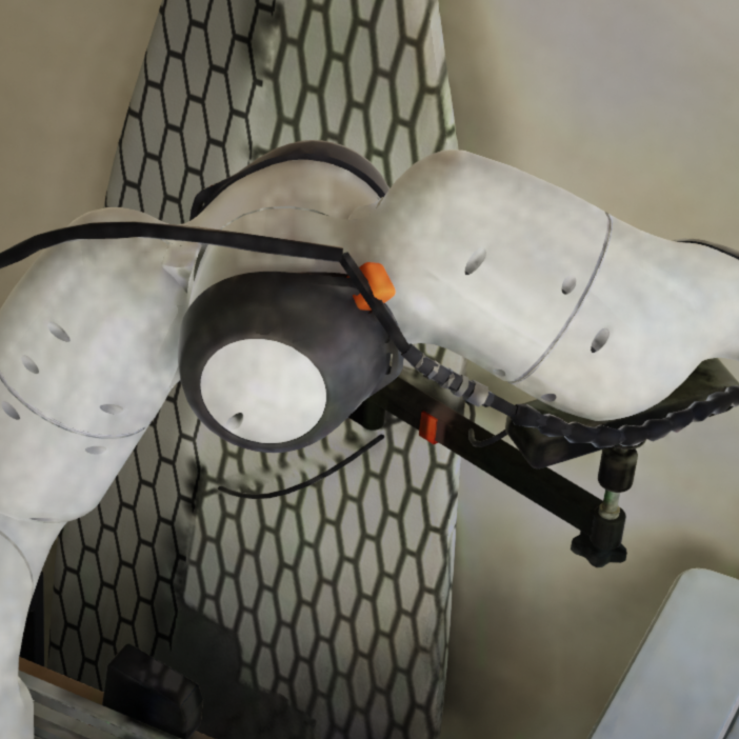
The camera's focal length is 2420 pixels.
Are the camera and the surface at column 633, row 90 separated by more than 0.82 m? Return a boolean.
True
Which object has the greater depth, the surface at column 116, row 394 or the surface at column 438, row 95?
The surface at column 438, row 95
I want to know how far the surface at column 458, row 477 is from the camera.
Approx. 1.96 m
